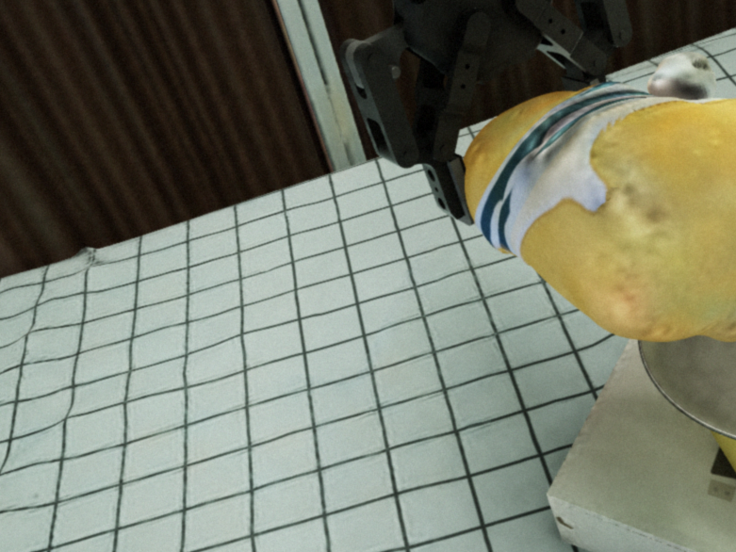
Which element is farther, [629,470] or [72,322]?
[72,322]

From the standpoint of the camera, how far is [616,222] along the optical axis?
33.3 cm

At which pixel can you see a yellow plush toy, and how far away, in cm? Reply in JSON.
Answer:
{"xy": [597, 166], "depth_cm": 33.2}

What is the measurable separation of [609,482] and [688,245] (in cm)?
19.1

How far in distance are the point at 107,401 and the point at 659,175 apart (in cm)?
49.1

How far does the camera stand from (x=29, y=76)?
823 millimetres

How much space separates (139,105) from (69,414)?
1.120 ft

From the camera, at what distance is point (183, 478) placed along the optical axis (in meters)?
0.613

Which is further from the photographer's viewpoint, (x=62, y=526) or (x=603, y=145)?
(x=62, y=526)

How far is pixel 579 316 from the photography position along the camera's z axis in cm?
63.1

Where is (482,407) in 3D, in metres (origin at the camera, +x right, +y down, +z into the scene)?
(0.076, 0.088, 0.592)

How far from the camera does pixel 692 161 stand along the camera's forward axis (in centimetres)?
32.7

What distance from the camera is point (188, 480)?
0.611m

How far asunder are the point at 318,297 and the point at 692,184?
16.78 inches

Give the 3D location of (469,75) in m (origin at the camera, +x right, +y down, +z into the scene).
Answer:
(0.046, -0.090, 0.403)

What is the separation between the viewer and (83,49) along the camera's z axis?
0.835m

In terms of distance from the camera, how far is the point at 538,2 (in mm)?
402

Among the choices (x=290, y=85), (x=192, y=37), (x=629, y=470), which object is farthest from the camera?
(x=290, y=85)
